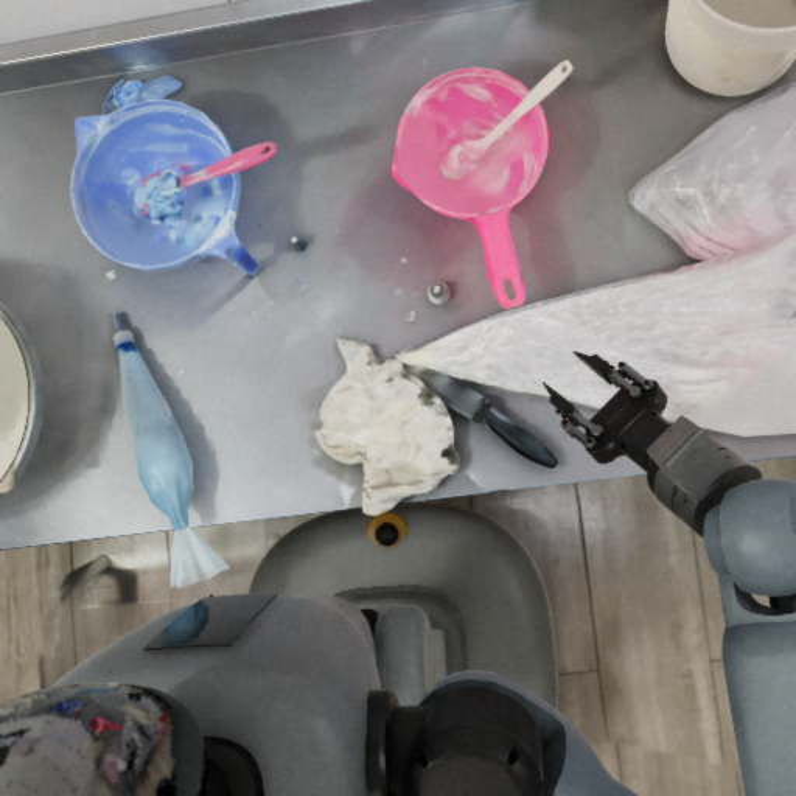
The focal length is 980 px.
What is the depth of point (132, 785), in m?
0.499
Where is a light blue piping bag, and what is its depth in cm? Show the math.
Location: (171, 478)
Edge pixels: (123, 343), (201, 581)
Size in pixels = sqrt((201 - 123)^2 + (581 - 343)^2) = 250 px
True size ≈ 29.7 cm
Depth = focal length * true size / size in pixels = 980 * 29.7 / 250 = 116.4 cm
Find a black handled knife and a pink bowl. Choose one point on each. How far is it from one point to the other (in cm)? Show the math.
Black handled knife: pixel (529, 450), depth ≈ 110.5 cm
Pink bowl: pixel (518, 160), depth ≈ 115.1 cm
Gap in the image plane ≈ 33.6 cm
Depth gap = 115.1 - 110.5 = 4.6 cm
Distance = sqrt(gap in the image plane^2 + depth gap^2) = sqrt(33.6^2 + 4.6^2) = 33.9 cm
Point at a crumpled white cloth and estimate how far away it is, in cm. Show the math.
Location: (408, 442)
Edge pixels: (345, 370), (426, 492)
Size in pixels = sqrt((426 - 345)^2 + (492 - 370)^2) = 146 px
True size ≈ 16.9 cm
Depth = focal length * true size / size in pixels = 980 * 16.9 / 146 = 113.4 cm
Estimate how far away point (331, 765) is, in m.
0.688
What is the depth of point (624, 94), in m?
1.148
